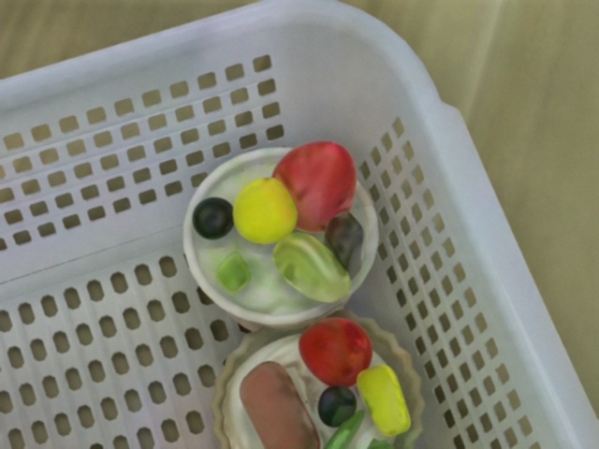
At what distance from the camera does the white plastic basket at x=325, y=88 appear, in centimeters? Round it.
=> 59
What's the camera depth reading for the cupcake at x=250, y=214, in centimeters? Round it.
=> 56
Using depth, how far is the cupcake at x=250, y=214 from the white plastic basket at x=325, y=88, in centimeters? Round it.
=> 6
